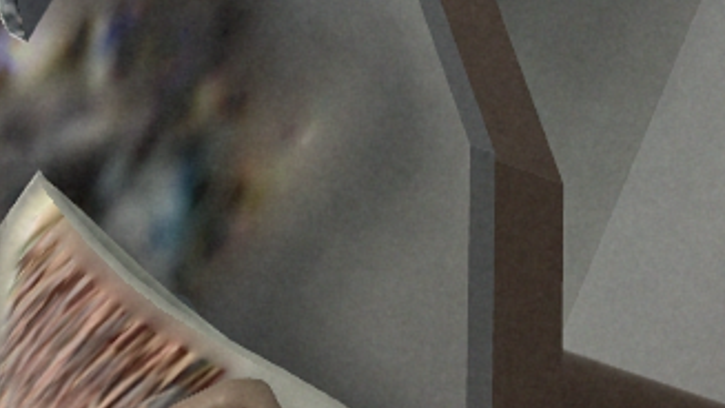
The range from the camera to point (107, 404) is 1.32 m.
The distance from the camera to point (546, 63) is 2.51 m.
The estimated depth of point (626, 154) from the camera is 2.44 m.
